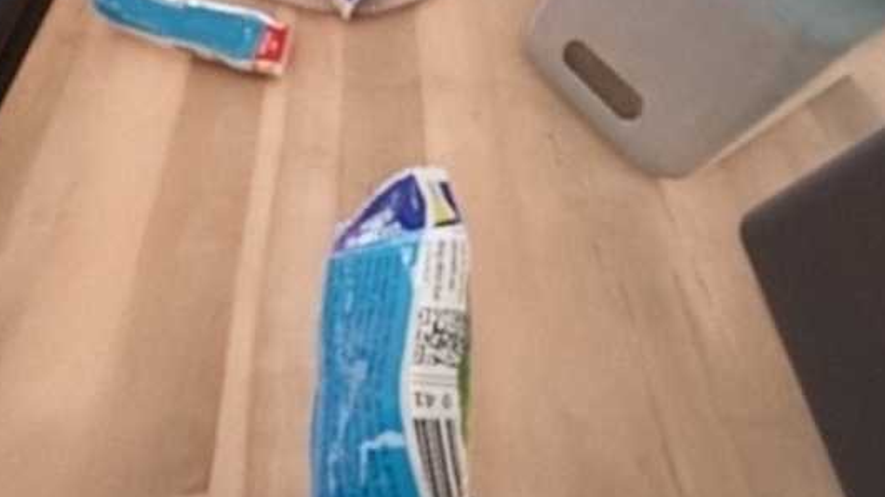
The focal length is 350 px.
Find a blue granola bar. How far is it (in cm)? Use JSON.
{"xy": [374, 312], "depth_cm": 7.2}
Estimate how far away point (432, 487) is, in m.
0.062
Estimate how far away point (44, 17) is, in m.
0.224
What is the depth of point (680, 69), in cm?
15.6
